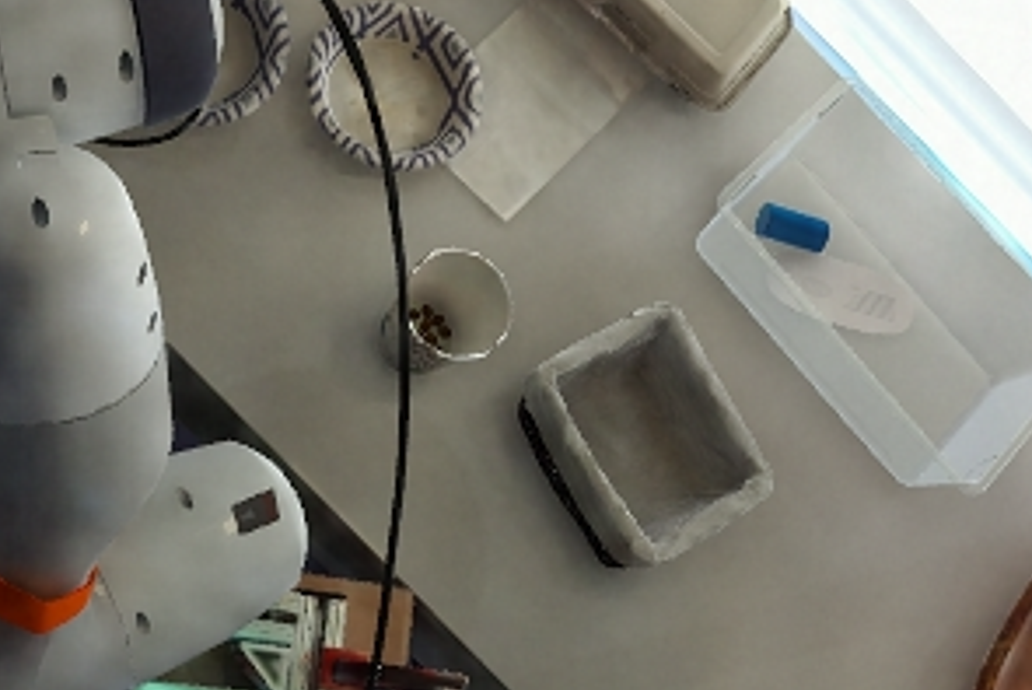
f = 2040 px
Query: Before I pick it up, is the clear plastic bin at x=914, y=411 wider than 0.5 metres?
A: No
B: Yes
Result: A: No
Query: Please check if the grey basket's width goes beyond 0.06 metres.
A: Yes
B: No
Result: A: Yes
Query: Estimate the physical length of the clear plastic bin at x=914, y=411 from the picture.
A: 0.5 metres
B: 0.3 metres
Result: B: 0.3 metres
